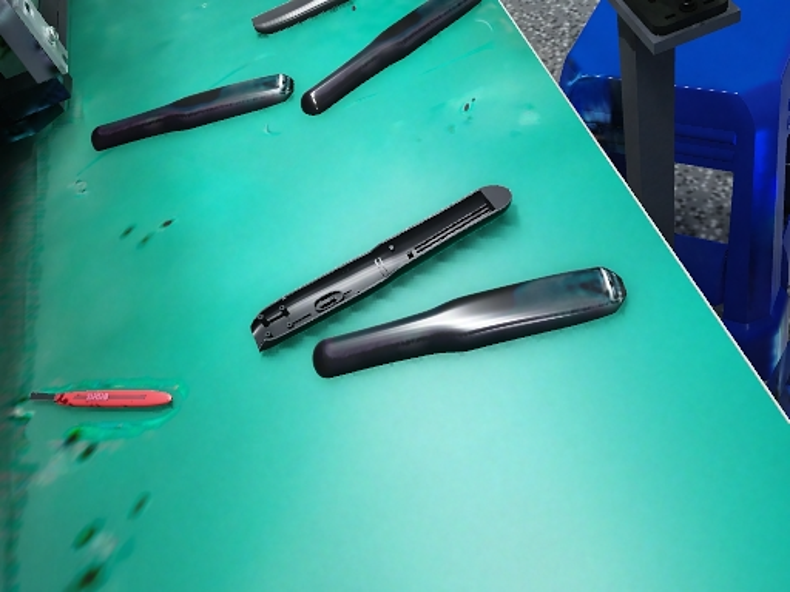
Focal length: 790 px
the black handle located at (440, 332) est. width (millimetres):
42
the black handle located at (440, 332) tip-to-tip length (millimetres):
231
